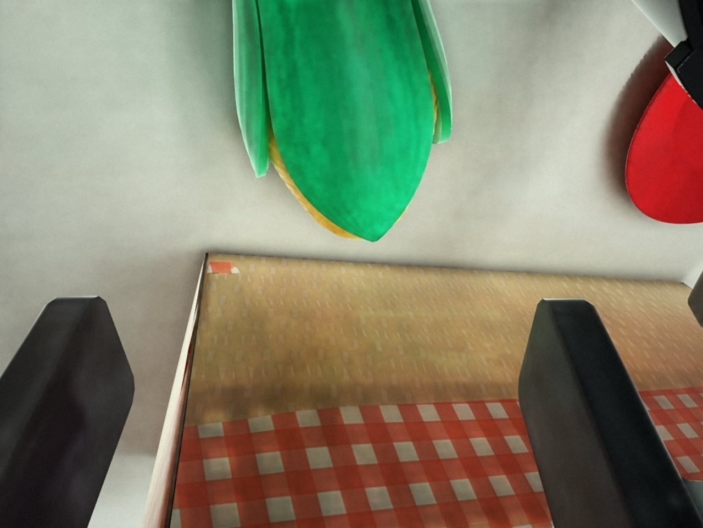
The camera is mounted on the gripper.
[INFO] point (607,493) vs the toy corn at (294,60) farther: the toy corn at (294,60)
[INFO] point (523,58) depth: 151mm
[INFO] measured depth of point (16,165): 138mm
